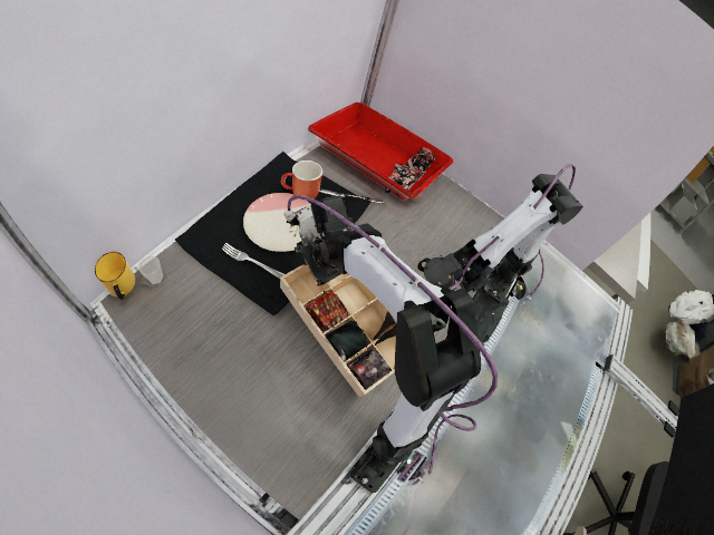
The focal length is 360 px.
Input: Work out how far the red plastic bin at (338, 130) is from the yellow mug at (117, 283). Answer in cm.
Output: Roughly 90.5 centimeters.
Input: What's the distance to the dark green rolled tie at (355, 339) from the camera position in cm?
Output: Roughly 72.6 centimeters.
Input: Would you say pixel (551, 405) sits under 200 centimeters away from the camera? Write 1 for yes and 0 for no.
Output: 1
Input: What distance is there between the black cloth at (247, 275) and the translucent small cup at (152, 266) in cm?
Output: Roughly 25.3 centimeters.
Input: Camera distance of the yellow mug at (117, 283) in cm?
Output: Roughly 71.1 centimeters.
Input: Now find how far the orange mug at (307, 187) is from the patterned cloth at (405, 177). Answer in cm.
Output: Roughly 35.6 centimeters.
